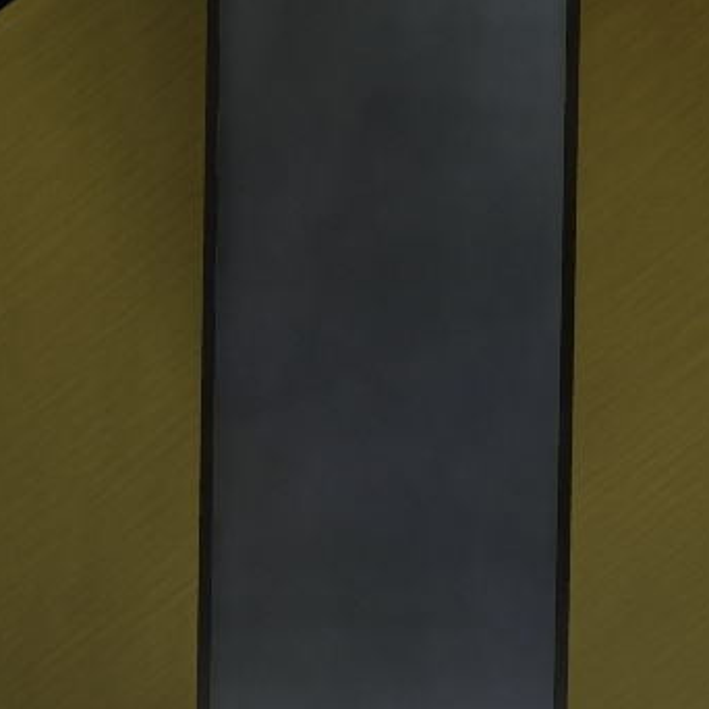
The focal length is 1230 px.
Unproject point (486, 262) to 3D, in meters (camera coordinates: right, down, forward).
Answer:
(0.013, -0.009, 0.121)

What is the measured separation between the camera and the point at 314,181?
12.0 centimetres

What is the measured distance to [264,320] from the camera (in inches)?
4.78

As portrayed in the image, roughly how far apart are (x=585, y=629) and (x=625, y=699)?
0.025 m

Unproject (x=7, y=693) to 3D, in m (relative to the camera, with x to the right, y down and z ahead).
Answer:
(-0.110, 0.106, 0.398)

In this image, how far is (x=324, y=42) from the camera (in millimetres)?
119

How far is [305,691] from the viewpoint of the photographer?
12.5 cm

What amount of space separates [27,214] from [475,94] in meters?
0.290

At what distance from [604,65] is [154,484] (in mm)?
193

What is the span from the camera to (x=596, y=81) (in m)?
0.378

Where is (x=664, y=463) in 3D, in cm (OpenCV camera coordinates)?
(9.7, 3.4, 38.8)

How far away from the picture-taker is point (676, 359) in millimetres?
385

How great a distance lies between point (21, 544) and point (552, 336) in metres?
0.306

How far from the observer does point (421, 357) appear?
0.122m

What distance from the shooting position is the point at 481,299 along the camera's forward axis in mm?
121

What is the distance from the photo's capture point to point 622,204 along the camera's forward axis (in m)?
0.381
